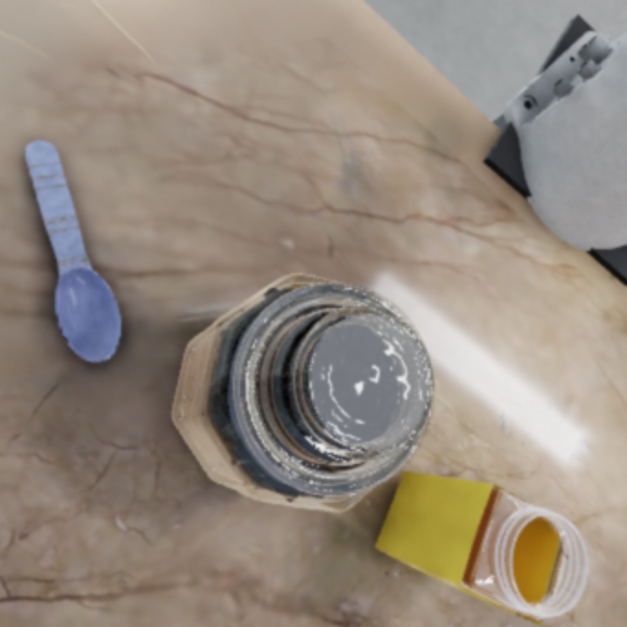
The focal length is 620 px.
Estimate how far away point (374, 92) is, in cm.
50.2
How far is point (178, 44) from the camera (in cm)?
45.0
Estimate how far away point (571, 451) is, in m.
0.488
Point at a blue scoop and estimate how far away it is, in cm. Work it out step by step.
Position in the image: (92, 329)
Endpoints: (30, 143), (103, 361)
Apparent span = √((103 − 30)² + (361 − 143)²) = 230 px
Physical span ≈ 14.5 cm
Depth = focal length × physical span / apparent span = 620 × 14.5 / 230 = 39.1 cm
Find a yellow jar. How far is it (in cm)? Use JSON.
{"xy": [516, 534], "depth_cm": 31.0}
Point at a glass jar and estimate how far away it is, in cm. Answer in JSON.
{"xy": [211, 360], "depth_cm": 29.4}
